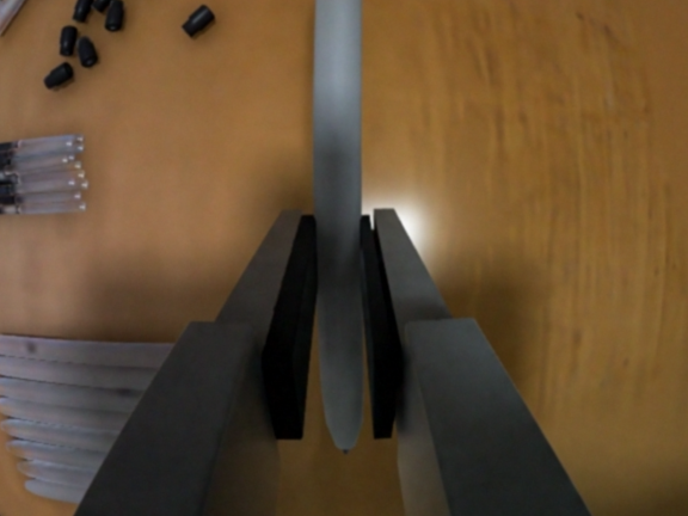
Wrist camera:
1. What lateral offset do the fingertips have to make up to be aligned with the thin rod near x=8, y=145?
A: left 14.8 cm B: right 14.8 cm
A
2. Approach-axis distance from fingertips to the translucent pen barrel near x=26, y=391, please.
A: 3.8 cm B: 9.7 cm C: 6.1 cm D: 2.4 cm
D
3. You're looking through the wrist camera. How would you move to aim straight at the translucent pen barrel near x=26, y=391?
A: left 13.8 cm, up 7.7 cm B: right 13.8 cm, up 7.7 cm C: right 13.8 cm, down 7.7 cm D: left 13.8 cm, down 7.7 cm
D
